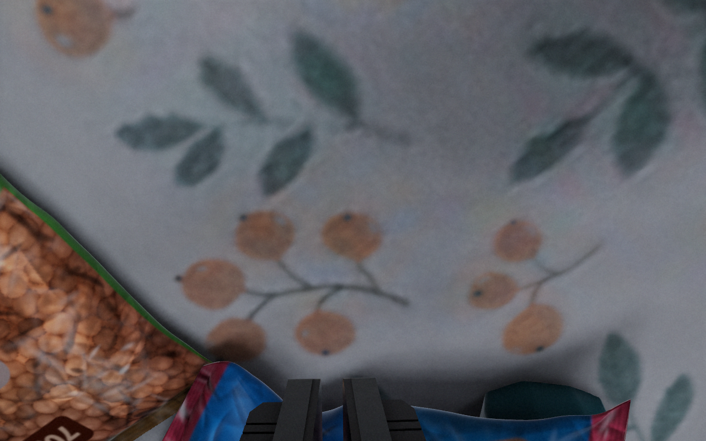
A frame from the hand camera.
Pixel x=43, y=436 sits 25.8 cm from the camera.
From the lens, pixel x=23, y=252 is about 22.5 cm away.
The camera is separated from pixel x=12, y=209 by 22.4 cm.
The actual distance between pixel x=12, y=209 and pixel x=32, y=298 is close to 2.8 cm.
